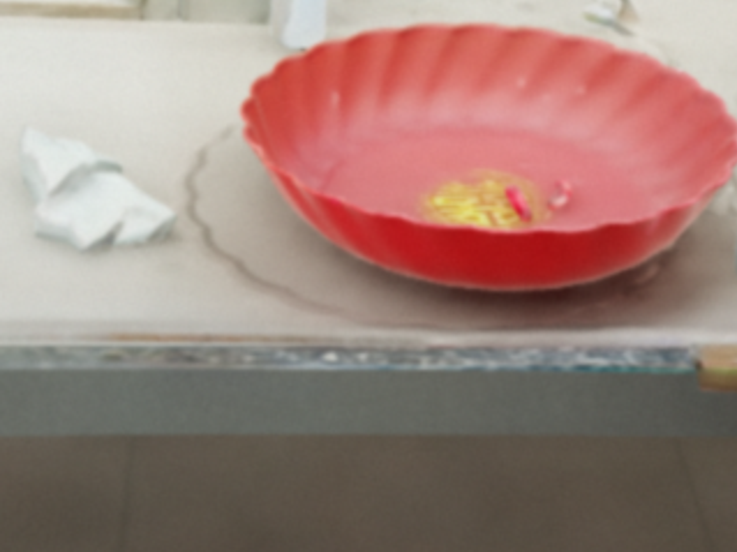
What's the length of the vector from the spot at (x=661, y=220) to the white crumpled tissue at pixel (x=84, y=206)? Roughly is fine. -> 27 centimeters.
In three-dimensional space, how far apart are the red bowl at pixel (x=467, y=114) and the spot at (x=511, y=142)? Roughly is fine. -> 3 centimeters.
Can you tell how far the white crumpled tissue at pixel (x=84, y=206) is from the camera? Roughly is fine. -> 85 centimeters.
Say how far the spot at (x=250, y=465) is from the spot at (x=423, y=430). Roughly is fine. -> 110 centimeters.
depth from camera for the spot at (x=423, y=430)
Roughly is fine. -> 79 centimeters.
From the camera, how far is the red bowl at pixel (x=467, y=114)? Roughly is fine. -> 98 centimeters.
